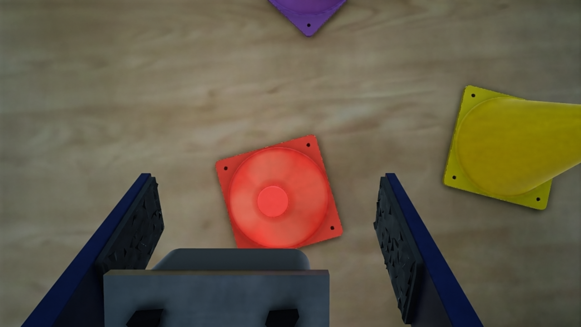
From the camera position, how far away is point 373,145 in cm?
49.3

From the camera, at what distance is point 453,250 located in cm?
48.4

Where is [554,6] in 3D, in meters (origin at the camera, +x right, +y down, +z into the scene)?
(0.337, -0.200, 0.506)

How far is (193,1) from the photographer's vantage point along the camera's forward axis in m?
0.506

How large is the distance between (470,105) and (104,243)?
47.5cm

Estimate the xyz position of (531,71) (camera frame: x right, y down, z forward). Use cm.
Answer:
(30.4, -11.6, 50.0)

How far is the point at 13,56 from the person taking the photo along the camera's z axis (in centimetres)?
50.0

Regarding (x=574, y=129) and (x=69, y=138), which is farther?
(x=69, y=138)

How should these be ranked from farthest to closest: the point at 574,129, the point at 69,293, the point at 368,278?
the point at 368,278 > the point at 574,129 > the point at 69,293

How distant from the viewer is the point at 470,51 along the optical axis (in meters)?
0.502

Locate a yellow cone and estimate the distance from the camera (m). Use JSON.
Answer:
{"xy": [522, 161], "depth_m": 0.404}

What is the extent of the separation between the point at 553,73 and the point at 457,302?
518 millimetres

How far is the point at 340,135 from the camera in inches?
19.45

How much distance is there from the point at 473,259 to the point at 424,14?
312mm

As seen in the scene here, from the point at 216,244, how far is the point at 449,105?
336 mm

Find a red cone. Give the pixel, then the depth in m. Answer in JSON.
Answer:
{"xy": [276, 183], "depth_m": 0.321}

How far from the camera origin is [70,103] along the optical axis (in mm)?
496

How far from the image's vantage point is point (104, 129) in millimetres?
494

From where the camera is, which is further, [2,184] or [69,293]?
[2,184]
